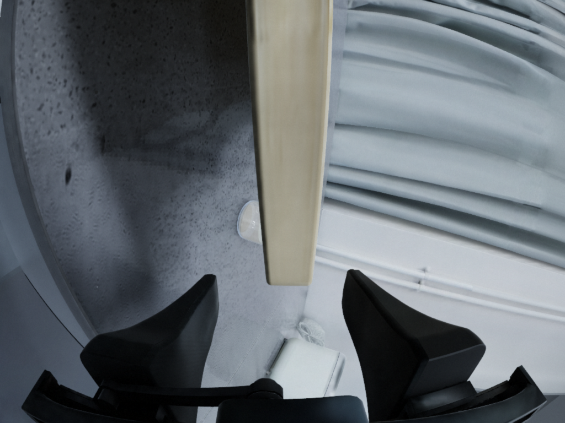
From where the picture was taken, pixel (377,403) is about 2.8 inches away.
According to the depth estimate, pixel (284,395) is 23.5 inches from the camera.
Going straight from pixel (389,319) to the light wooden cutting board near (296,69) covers 2.9 inches.
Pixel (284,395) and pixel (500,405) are 28.0 inches apart.
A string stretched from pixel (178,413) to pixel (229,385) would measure 15.8 inches.
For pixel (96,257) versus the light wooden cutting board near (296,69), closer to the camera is the light wooden cutting board near (296,69).
